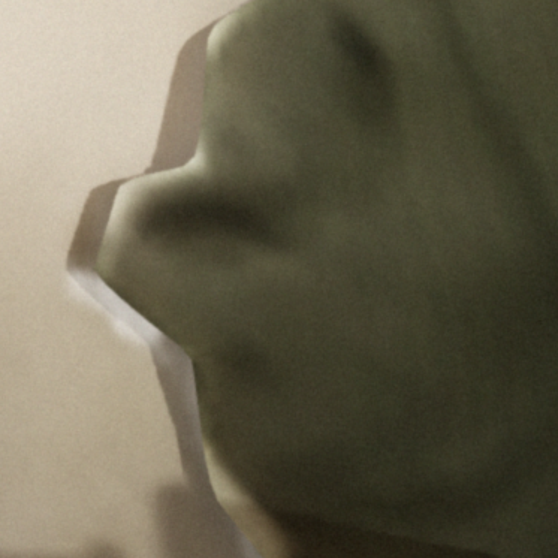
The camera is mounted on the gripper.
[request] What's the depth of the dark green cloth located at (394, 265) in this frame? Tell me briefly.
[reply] 16.2 cm from the camera.
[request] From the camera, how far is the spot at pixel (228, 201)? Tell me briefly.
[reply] Roughly 17.9 cm from the viewpoint.
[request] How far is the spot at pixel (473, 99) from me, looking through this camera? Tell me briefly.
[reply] Depth: 17.5 cm.
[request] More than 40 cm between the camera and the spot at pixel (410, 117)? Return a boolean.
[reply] False
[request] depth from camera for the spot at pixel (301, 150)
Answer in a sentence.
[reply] That's 17.6 cm.
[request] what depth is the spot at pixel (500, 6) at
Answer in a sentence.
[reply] It's roughly 18.5 cm from the lens.
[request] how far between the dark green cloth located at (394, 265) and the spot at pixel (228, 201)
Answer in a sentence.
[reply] That's roughly 3.1 cm.
